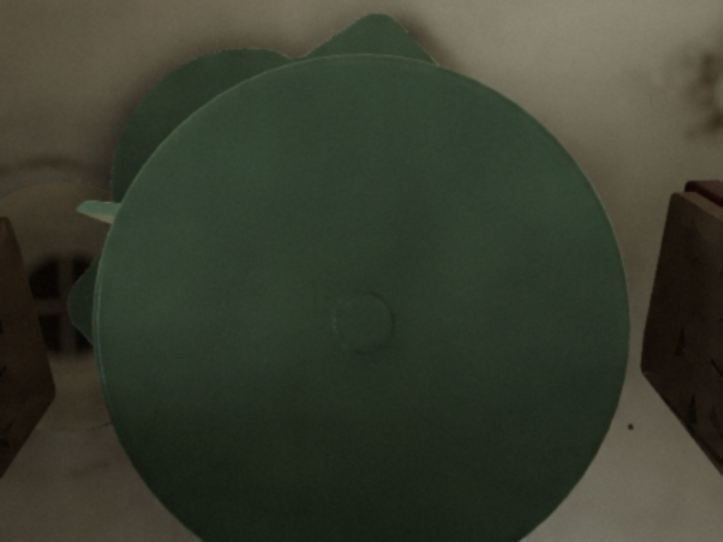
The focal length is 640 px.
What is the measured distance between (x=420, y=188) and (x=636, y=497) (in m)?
0.11

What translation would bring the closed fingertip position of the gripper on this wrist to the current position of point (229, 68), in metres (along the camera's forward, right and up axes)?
(0.053, -0.024, 0.042)

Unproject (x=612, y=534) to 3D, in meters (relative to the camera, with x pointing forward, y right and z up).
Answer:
(0.131, 0.051, -0.054)

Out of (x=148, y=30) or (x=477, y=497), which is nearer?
(x=477, y=497)

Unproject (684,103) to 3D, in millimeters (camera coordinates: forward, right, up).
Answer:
(133, 67, 35)

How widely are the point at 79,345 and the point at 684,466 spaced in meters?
0.13

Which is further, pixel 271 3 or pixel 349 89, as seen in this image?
pixel 271 3

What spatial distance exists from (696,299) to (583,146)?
77 millimetres

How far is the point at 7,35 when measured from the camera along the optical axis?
0.425 feet

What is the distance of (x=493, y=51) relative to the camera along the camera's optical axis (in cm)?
13.2

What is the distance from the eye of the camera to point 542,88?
13.2 centimetres

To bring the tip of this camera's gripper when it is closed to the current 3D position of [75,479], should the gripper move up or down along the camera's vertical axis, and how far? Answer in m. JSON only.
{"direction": "down", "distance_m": 0.039}

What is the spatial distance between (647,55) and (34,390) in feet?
0.42

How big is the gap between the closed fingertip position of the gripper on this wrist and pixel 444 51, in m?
0.08

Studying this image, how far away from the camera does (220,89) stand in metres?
0.12

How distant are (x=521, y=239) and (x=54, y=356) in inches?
4.40

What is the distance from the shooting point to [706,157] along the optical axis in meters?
0.13

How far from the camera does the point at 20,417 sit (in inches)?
2.59

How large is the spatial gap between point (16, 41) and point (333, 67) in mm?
111

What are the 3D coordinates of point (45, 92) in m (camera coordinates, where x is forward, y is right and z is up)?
(0.130, -0.064, 0.036)

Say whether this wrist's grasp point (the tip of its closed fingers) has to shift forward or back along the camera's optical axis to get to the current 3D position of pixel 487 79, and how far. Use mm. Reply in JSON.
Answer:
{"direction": "forward", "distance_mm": 61}

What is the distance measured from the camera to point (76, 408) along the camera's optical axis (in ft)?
0.42

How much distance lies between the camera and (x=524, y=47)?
5.18 inches

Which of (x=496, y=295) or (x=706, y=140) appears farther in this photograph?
(x=706, y=140)

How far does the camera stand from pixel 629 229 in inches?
5.25
